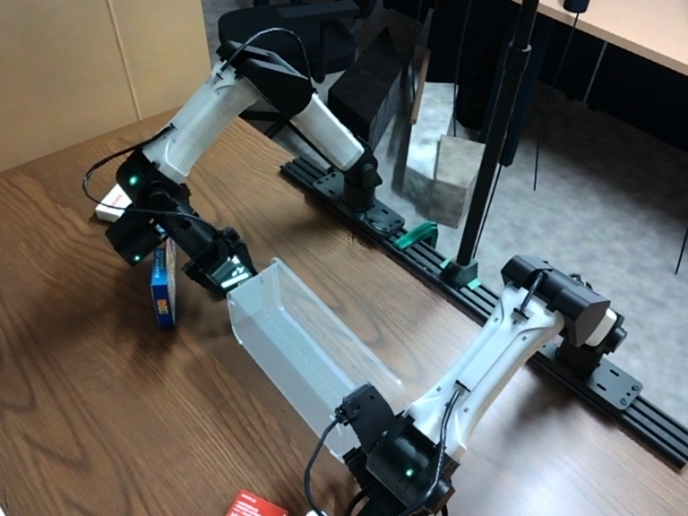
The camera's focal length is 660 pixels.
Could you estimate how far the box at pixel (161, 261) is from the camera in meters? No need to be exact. 1.1 m.
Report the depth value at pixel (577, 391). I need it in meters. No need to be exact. 1.1 m.
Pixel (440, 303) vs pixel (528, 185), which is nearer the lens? Pixel (440, 303).
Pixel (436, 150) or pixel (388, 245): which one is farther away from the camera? Pixel (436, 150).
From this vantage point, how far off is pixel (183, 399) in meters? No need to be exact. 1.0 m.
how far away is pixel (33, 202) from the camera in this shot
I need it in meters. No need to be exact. 1.3 m.
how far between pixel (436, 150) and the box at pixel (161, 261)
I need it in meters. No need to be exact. 1.6 m.
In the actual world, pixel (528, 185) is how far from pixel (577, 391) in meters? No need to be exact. 1.7 m.
